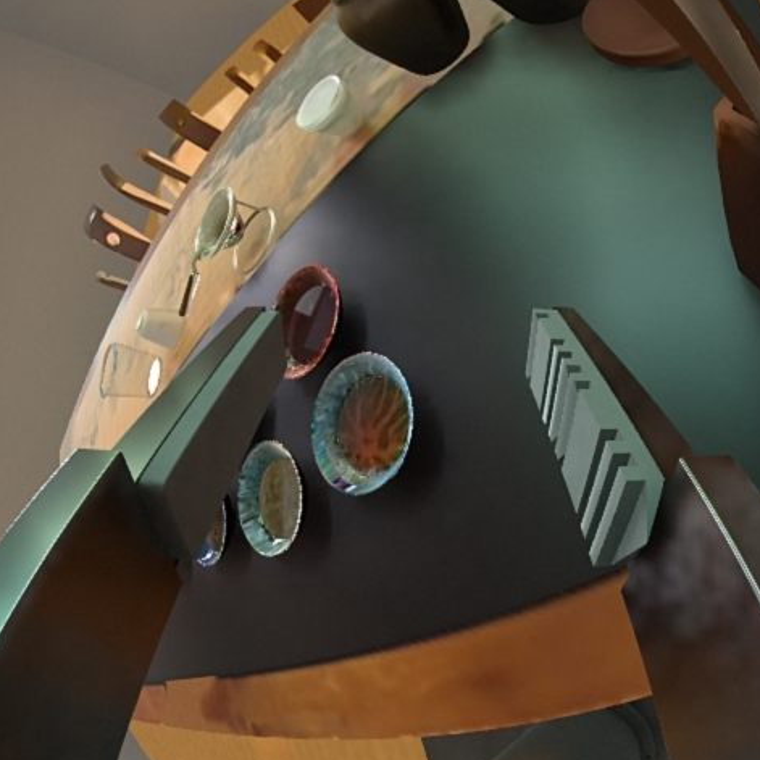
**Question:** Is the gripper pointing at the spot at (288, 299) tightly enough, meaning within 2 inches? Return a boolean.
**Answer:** False

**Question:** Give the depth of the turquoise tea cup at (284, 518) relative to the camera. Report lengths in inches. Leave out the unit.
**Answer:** 13.0

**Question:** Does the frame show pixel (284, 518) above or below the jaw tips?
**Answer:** Below

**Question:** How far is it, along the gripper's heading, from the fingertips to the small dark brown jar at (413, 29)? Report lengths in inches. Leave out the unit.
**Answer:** 11.3

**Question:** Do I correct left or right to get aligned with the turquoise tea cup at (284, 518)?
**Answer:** left

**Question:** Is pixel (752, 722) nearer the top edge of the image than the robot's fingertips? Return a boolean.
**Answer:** False

